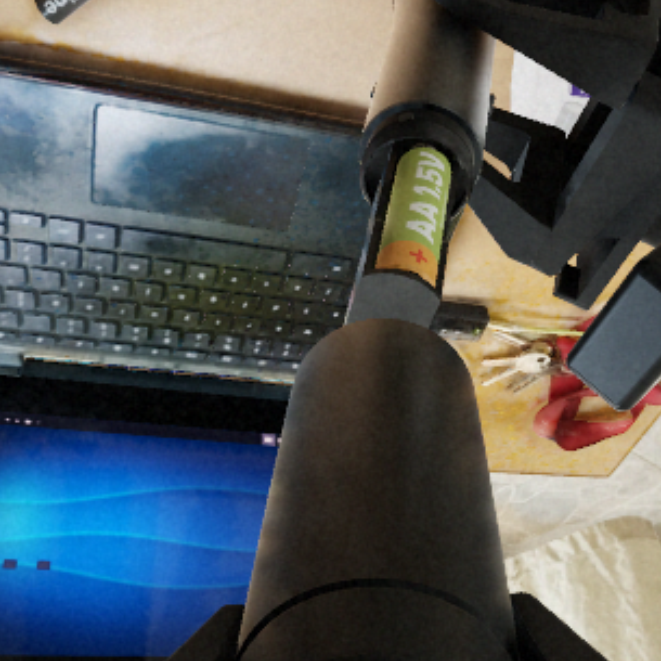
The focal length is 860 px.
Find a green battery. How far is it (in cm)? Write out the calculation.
Location: (406, 230)
Endpoints: (388, 208), (443, 219)
Apparent span = √((443 − 388)² + (219 − 208)²) = 56 px
Physical span ≈ 1.4 cm
Depth = focal length × physical span / apparent span = 860 × 1.4 / 56 = 21.5 cm
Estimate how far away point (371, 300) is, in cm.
19.6
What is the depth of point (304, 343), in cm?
57.1
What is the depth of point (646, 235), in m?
0.29
